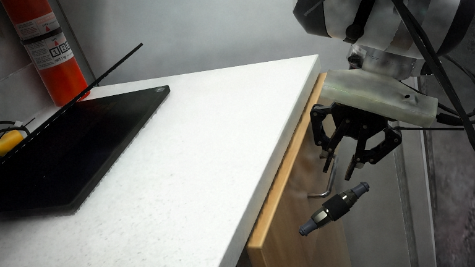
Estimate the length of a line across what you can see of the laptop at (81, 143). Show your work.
True size ≈ 10.7 cm
Endpoints: (55, 112), (105, 173)
Apparent size = √((105 - 55)² + (173 - 112)²) = 79 px
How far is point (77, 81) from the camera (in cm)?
93.8
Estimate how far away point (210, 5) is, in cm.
88.5
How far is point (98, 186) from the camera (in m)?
0.57
